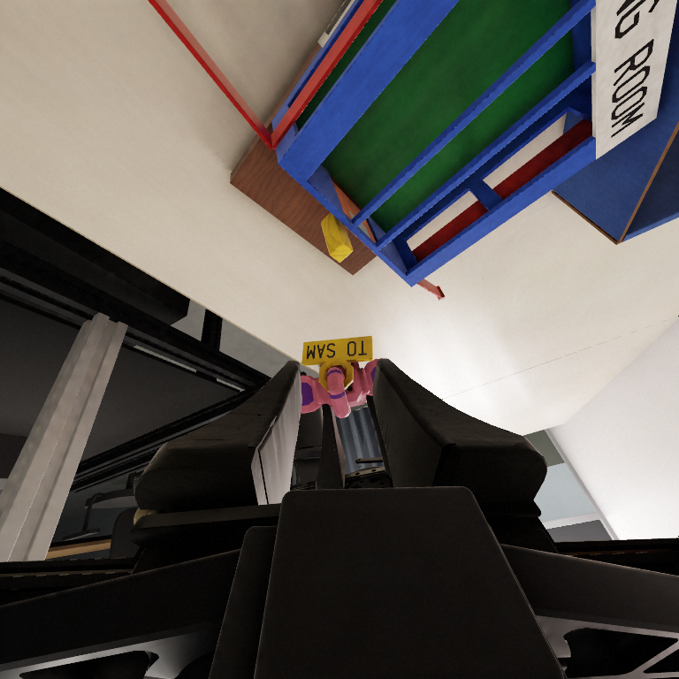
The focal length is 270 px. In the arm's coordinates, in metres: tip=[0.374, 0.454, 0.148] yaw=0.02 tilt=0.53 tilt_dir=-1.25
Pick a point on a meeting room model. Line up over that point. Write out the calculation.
Meeting room model: pixel (389, 116)
Spot straight below the gripper: (302, 205)
Gap right in the picture ≈ 0.061 m
Gap up in the picture ≈ 0.054 m
Picture right, in the arm's axes = (cos(yaw), sin(yaw)) = (cos(0.02), sin(0.02)) = (1.000, 0.020)
Picture up, in the arm's axes = (-sin(yaw), cos(yaw)) = (-0.020, 1.000)
Move = gap right * picture right + gap up * picture up = 0.061 * (1.000, 0.020) + 0.054 * (-0.020, 1.000) = (0.060, 0.055) m
New position = tip + move = (0.374, 0.454) + (0.060, 0.055) = (0.434, 0.509) m
Distance to move = sqrt(0.060^2 + 0.055^2) = 0.081 m
Lined up to begin with (within 0.02 m)? 0.081 >= 0.02, so no
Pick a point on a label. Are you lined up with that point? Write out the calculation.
Label: pixel (354, 346)
Spot straight below the gripper: (302, 205)
Gap right in the picture ≈ 0.020 m
Gap up in the picture ≈ -0.039 m
Picture right, in the arm's axes = (cos(yaw), sin(yaw)) = (cos(0.02), sin(0.02)) = (1.000, 0.020)
Picture up, in the arm's axes = (-sin(yaw), cos(yaw)) = (-0.020, 1.000)
Move = gap right * picture right + gap up * picture up = 0.020 * (1.000, 0.020) + (-0.039) * (-0.020, 1.000) = (0.021, -0.039) m
New position = tip + move = (0.374, 0.454) + (0.021, -0.039) = (0.395, 0.415) m
Distance to move = sqrt(0.021^2 + (-0.039)^2) = 0.044 m
Lined up (within 0.02 m)? 0.044 >= 0.02, so no
